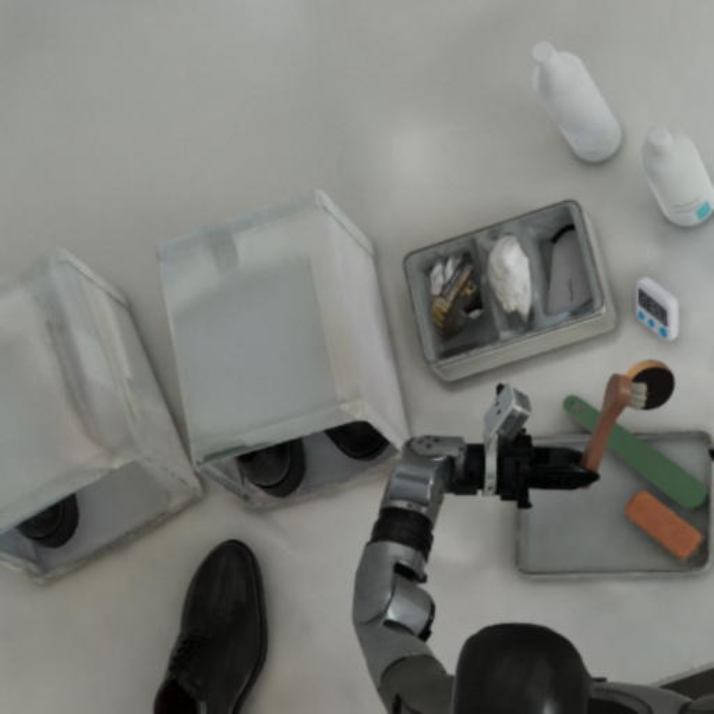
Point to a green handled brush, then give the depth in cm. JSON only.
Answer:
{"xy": [667, 481], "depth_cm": 232.9}

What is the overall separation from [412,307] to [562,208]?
0.21m

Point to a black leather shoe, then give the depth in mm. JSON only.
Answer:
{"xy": [209, 612], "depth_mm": 2428}

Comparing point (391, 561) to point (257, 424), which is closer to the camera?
point (391, 561)

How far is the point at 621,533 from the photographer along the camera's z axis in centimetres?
235.1

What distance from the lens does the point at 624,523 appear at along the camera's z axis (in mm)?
2354

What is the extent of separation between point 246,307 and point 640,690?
716 millimetres

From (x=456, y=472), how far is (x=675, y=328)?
12.71 inches

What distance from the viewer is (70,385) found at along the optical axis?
8.075ft

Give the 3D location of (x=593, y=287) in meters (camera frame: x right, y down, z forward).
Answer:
(0.265, -0.078, 2.396)

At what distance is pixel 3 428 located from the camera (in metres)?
2.47

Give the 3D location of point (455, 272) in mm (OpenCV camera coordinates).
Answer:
(114, -98, 2479)

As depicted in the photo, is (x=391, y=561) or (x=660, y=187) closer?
(x=391, y=561)

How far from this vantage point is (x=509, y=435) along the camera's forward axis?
7.282ft

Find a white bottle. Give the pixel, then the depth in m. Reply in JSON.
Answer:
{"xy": [569, 98], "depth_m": 2.364}

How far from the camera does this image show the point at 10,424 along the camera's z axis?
8.112 feet

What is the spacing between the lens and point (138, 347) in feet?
8.62

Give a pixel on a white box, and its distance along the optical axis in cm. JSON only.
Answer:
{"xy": [311, 340], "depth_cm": 236.5}

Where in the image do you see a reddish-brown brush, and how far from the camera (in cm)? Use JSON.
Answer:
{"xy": [621, 391], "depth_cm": 219.7}

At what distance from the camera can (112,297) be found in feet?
8.63

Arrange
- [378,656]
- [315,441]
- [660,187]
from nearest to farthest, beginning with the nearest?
[378,656], [660,187], [315,441]

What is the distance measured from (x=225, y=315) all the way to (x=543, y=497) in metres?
0.41
